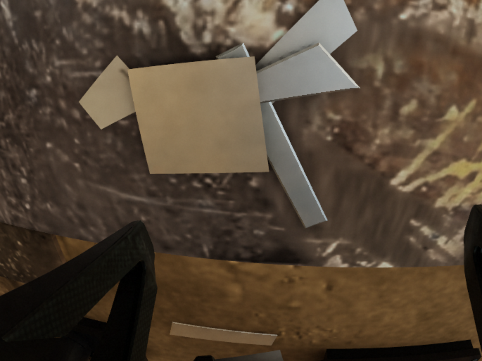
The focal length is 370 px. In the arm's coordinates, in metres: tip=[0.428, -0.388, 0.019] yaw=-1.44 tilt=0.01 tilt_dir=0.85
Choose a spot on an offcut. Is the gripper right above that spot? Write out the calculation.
Offcut: at (293, 70)
Where the gripper would land: (301, 90)
Offset right in the image ≈ -0.004 m
Offset up in the image ≈ 0.012 m
Image right, in the arm's axes = (cos(yaw), sin(yaw)) = (cos(-1.44), sin(-1.44)) = (0.130, -0.991)
Image up, in the arm's axes = (-sin(yaw), cos(yaw)) = (0.991, 0.130)
Move = offset right × image right + offset up × image up = -0.004 × (0.130, -0.991) + 0.012 × (0.991, 0.130) = (0.011, 0.006) m
Target = tip + move = (0.428, -0.388) + (0.011, 0.006) = (0.439, -0.382) m
Distance to move = √(0.011² + 0.006²) = 0.013 m
Lined up (within 0.02 m)? 0.013 < 0.02, so yes
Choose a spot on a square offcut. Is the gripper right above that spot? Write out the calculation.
Square offcut: at (219, 93)
Where the gripper would land: (301, 90)
Offset right in the image ≈ -0.044 m
Offset up in the image ≈ 0.002 m
Image right, in the arm's axes = (cos(yaw), sin(yaw)) = (cos(-1.44), sin(-1.44)) = (0.130, -0.991)
Image up, in the arm's axes = (-sin(yaw), cos(yaw)) = (0.991, 0.130)
Move = offset right × image right + offset up × image up = -0.044 × (0.130, -0.991) + 0.002 × (0.991, 0.130) = (-0.004, 0.044) m
Target = tip + move = (0.428, -0.388) + (-0.004, 0.044) = (0.424, -0.344) m
Distance to move = √((-0.004)² + 0.044²) = 0.044 m
Lined up (within 0.02 m)? 0.044 ≥ 0.02, so no
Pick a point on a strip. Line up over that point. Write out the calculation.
Strip: at (276, 148)
Where the gripper would land: (301, 90)
Offset right in the image ≈ -0.016 m
Offset up in the image ≈ -0.037 m
Image right, in the arm's axes = (cos(yaw), sin(yaw)) = (cos(-1.44), sin(-1.44)) = (0.130, -0.991)
Image up, in the arm's axes = (-sin(yaw), cos(yaw)) = (0.991, 0.130)
Move = offset right × image right + offset up × image up = -0.016 × (0.130, -0.991) + (-0.037) × (0.991, 0.130) = (-0.039, 0.011) m
Target = tip + move = (0.428, -0.388) + (-0.039, 0.011) = (0.389, -0.377) m
Distance to move = √((-0.039)² + 0.011²) = 0.041 m
Lined up before the move (within 0.02 m)? 0.041 ≥ 0.02, so no
